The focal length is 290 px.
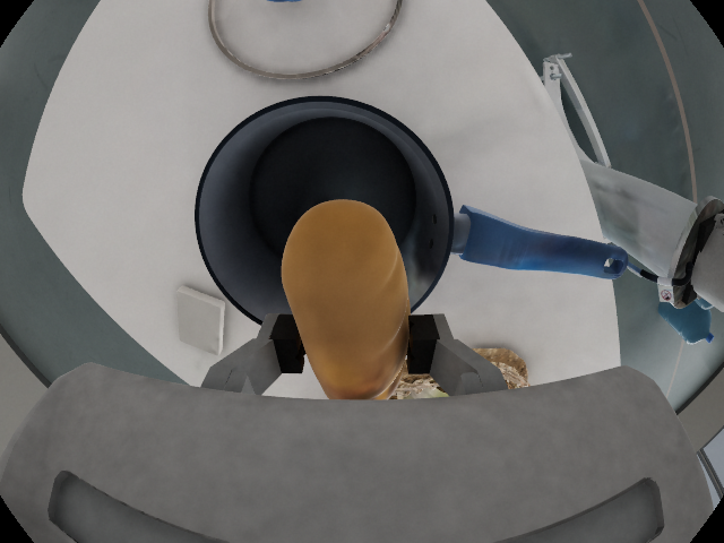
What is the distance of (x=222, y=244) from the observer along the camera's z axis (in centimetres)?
20.3

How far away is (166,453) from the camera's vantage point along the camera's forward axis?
4.6 cm

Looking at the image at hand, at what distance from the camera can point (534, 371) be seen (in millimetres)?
376

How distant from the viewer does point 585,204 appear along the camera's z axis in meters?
0.251

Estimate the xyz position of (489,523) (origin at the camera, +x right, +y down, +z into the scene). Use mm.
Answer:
(23, 46, 36)

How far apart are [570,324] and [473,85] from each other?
33.0 cm

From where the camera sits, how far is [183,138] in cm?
22.2

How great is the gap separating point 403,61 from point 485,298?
0.254 metres

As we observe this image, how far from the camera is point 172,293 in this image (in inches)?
12.04

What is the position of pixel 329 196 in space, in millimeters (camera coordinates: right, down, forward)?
(-28, -66, 251)

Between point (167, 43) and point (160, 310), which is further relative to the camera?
point (160, 310)

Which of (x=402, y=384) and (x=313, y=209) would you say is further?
(x=402, y=384)

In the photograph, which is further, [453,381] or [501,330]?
[501,330]

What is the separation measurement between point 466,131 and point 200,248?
0.763 feet

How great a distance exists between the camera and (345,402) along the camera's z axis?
0.065 meters

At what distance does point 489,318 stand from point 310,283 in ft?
0.975

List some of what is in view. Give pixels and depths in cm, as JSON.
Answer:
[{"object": "brown food", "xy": [343, 347], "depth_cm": 8.3}]

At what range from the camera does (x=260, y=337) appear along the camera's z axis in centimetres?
9.6
